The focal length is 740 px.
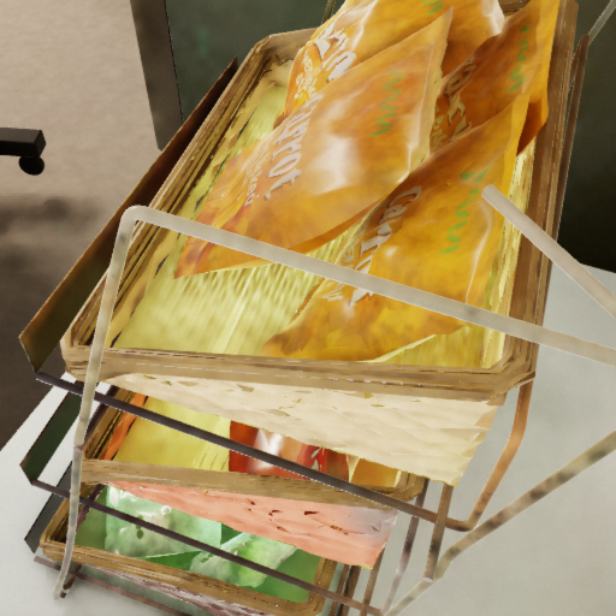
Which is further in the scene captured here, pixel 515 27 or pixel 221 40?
pixel 221 40

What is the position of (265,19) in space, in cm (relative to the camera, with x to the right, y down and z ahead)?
(-5.6, -37.5, 96.4)

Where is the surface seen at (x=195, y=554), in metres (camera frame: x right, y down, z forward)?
(-0.095, 0.207, 0.625)

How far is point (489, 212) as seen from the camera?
0.979 ft

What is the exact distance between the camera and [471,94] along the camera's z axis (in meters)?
0.372

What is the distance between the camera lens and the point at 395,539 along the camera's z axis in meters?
0.649

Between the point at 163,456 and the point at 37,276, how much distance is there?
1.647 meters

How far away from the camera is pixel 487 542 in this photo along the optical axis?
0.648m

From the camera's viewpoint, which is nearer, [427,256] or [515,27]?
[427,256]

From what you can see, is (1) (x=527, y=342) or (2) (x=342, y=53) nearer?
(1) (x=527, y=342)

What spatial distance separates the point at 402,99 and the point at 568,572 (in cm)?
47.1

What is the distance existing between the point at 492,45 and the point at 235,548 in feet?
1.319

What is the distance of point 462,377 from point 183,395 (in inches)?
5.90

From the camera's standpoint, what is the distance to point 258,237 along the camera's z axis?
1.143ft

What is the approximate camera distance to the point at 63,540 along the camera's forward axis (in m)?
0.626

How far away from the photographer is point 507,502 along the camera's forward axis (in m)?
0.673

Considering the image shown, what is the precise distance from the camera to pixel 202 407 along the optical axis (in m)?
0.368
